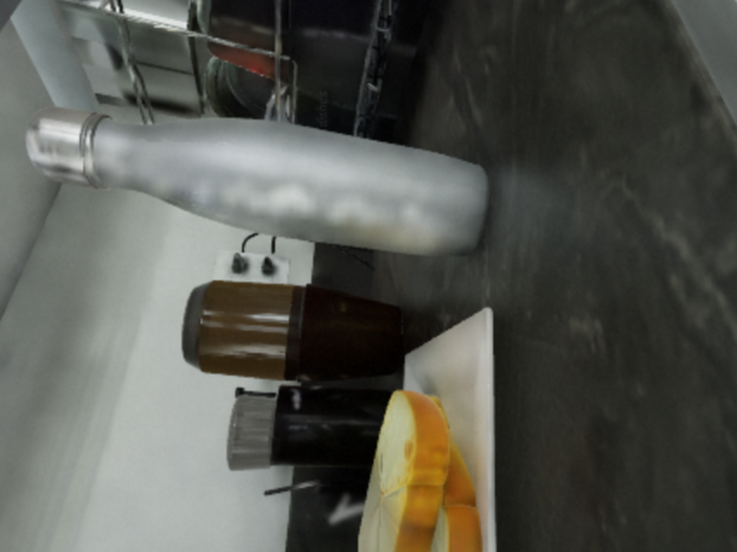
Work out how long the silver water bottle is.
25.7 cm
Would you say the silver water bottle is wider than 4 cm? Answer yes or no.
yes
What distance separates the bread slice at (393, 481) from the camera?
25.8 cm
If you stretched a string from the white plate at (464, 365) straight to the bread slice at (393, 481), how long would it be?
8.0 cm
